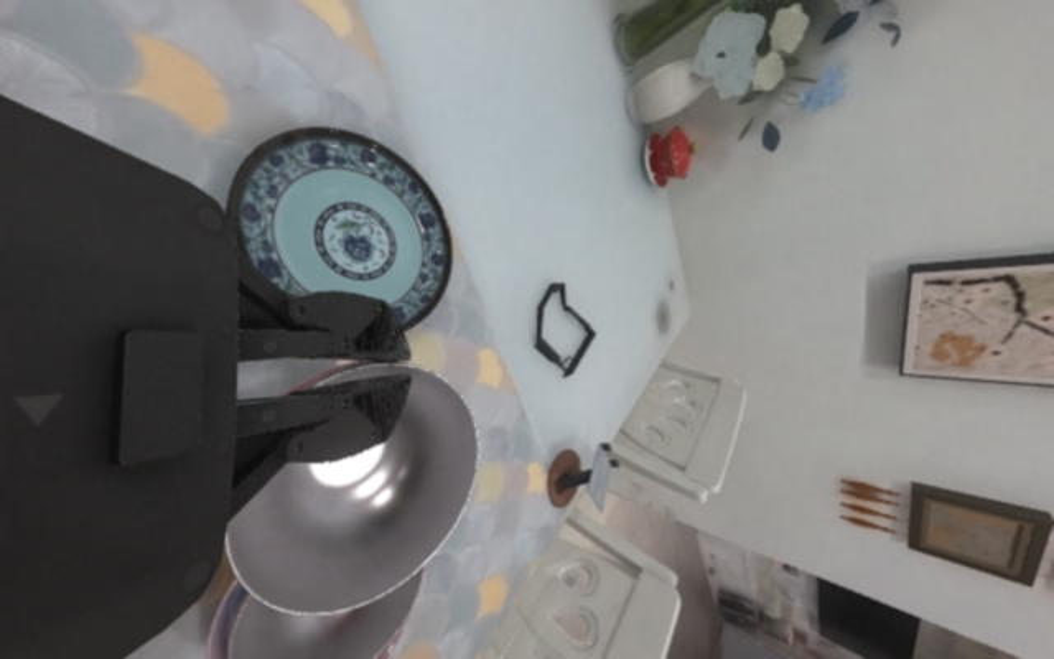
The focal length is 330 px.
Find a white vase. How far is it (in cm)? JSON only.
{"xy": [669, 99], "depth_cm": 66.7}
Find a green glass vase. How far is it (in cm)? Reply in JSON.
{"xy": [643, 25], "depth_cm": 61.2}
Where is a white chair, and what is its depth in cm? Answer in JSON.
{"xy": [723, 409], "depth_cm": 79.3}
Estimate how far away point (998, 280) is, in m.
0.593
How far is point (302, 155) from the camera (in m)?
0.264
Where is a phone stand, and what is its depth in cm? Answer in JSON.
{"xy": [564, 472], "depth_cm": 54.4}
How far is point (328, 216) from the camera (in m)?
0.283
